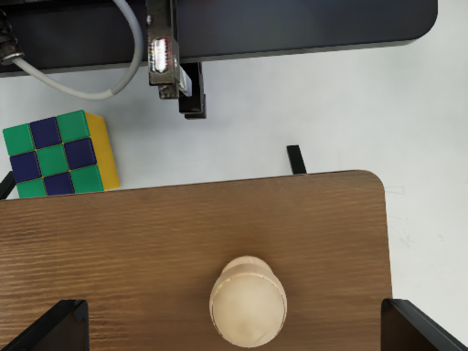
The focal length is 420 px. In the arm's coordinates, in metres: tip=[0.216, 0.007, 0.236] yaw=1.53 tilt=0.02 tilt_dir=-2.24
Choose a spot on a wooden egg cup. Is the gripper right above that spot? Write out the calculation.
Wooden egg cup: at (256, 269)
Spot straight below the gripper: (237, 228)
Error right in the picture: about 0.012 m
Error up in the picture: about -0.017 m
Picture right, in the arm's axes = (cos(yaw), sin(yaw)) = (cos(1.53), sin(1.53)) = (0.041, 0.999)
Picture up, in the arm's axes = (-sin(yaw), cos(yaw)) = (-0.999, 0.041)
Move = error right * picture right + error up * picture up = 0.012 * (0.041, 0.999) + (-0.017) * (-0.999, 0.041) = (0.017, 0.011) m
Goal = tip + move = (0.216, 0.007) + (0.017, 0.011) = (0.233, 0.018) m
Distance to move = sqrt(0.017^2 + 0.011^2) = 0.02025 m
Lined up (within 0.02 m)? 0.02025 >= 0.02, so no
